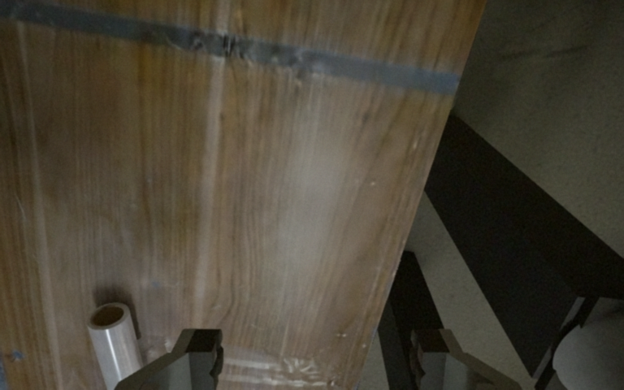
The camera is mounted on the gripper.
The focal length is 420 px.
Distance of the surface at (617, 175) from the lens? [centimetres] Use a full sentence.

The surface at (617, 175) lies at roughly 138.2 centimetres from the camera.

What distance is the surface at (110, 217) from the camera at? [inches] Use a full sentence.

The z-distance from the camera to the surface at (110, 217) is 17.6 inches.

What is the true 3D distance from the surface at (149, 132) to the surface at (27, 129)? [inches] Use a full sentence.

From the surface at (149, 132) to the surface at (27, 129) it is 4.6 inches.

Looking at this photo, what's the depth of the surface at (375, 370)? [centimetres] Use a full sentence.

The surface at (375, 370) appears at a camera distance of 176.9 centimetres.

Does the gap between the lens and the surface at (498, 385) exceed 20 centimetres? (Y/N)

N

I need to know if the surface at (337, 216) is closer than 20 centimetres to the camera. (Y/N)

N

